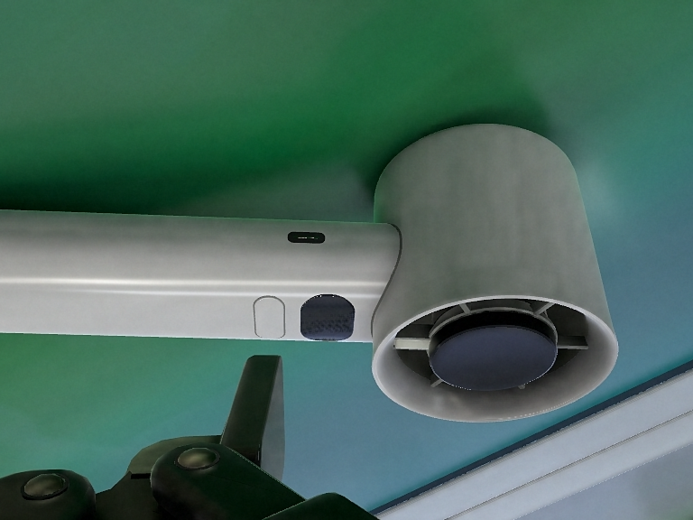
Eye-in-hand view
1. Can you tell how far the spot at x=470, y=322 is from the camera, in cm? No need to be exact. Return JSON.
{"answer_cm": 20}
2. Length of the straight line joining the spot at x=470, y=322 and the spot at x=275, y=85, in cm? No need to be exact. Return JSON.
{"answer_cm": 7}
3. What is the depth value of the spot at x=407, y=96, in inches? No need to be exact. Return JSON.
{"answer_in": 8}
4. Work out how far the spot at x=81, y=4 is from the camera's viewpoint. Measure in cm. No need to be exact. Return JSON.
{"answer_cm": 18}
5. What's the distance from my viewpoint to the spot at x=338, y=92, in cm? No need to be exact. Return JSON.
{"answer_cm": 21}
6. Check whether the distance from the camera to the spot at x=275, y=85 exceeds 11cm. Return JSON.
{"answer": true}
